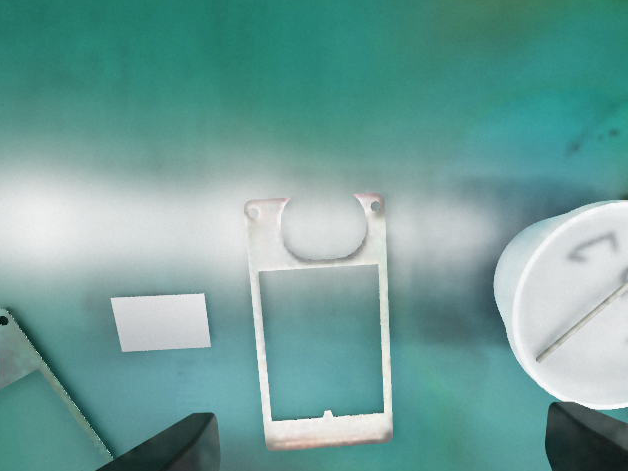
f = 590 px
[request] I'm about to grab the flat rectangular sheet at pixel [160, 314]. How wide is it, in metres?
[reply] 0.020 m
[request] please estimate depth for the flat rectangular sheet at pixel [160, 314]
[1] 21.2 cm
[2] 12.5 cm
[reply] [1] 21.2 cm
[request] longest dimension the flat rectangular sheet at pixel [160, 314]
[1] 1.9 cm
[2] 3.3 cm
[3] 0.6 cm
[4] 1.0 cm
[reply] [2] 3.3 cm
